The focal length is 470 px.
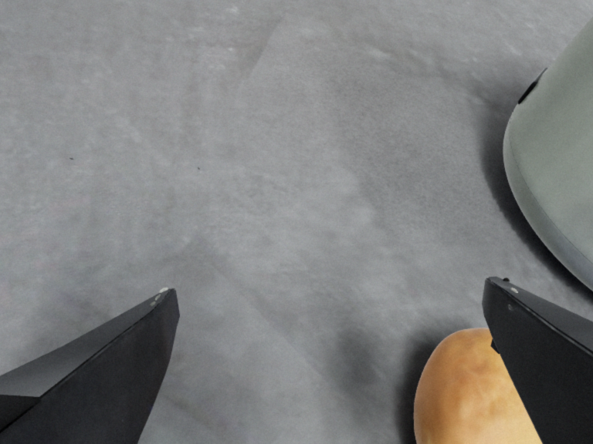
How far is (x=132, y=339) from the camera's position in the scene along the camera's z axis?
11.0cm

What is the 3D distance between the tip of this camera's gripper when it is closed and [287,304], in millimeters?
127

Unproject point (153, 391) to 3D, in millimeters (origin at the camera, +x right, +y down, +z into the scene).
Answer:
(-35, 42, 120)

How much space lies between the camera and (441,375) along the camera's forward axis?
21.6cm

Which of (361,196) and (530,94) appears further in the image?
(530,94)

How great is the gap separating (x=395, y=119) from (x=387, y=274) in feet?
0.512

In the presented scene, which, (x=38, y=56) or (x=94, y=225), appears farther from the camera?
(x=38, y=56)

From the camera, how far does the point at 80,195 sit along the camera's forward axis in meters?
0.272

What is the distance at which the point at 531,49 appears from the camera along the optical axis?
0.537 m

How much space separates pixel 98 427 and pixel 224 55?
1.097ft

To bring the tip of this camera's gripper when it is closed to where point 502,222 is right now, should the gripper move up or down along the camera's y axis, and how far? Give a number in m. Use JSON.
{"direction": "up", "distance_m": 0.023}

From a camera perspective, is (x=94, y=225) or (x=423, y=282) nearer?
(x=94, y=225)

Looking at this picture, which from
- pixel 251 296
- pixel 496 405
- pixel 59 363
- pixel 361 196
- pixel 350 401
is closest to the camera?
pixel 59 363

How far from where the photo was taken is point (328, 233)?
299 mm

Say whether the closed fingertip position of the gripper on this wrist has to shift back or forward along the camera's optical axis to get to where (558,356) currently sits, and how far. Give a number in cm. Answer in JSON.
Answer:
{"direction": "back", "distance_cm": 4.2}

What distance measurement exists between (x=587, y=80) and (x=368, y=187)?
0.494 ft

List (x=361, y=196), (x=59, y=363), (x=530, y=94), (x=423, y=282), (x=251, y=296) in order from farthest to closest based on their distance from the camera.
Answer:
(x=530, y=94) > (x=361, y=196) > (x=423, y=282) > (x=251, y=296) > (x=59, y=363)

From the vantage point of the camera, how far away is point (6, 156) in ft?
0.904

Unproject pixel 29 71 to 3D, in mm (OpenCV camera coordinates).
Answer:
(-174, -99, 320)

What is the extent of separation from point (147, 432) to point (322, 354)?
90mm

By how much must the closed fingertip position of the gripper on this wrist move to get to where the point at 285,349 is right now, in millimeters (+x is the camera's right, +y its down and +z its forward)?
(-15, 43, 108)

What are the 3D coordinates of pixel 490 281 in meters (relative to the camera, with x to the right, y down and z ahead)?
(0.054, 0.017, 0.128)

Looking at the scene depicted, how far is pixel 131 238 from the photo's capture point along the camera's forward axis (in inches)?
10.36

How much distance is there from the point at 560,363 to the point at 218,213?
220mm

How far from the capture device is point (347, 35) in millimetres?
449

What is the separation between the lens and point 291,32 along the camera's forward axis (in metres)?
0.428
